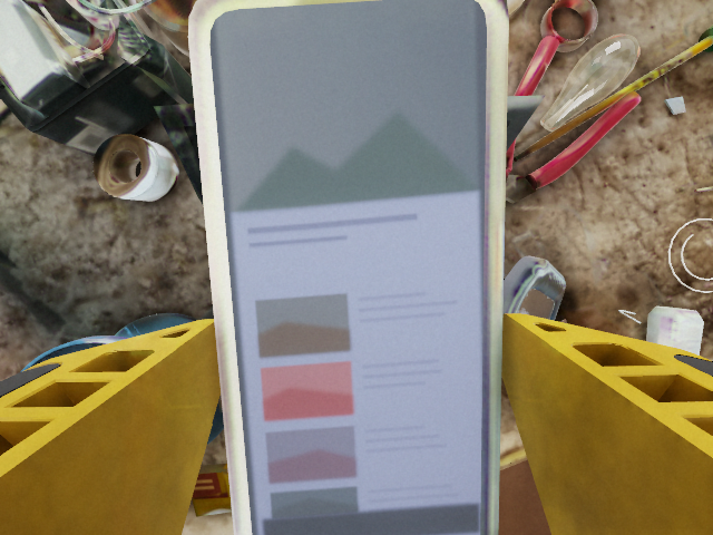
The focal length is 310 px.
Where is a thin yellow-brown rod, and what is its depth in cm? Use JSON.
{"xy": [596, 109], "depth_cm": 26.9}
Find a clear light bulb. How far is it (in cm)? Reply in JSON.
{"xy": [580, 87], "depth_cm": 25.6}
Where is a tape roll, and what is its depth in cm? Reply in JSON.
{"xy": [157, 164], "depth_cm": 25.6}
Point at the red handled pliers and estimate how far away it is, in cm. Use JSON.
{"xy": [565, 158], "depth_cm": 26.9}
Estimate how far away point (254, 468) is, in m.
0.090
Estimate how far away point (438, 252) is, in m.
0.084
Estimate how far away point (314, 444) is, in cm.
9.0
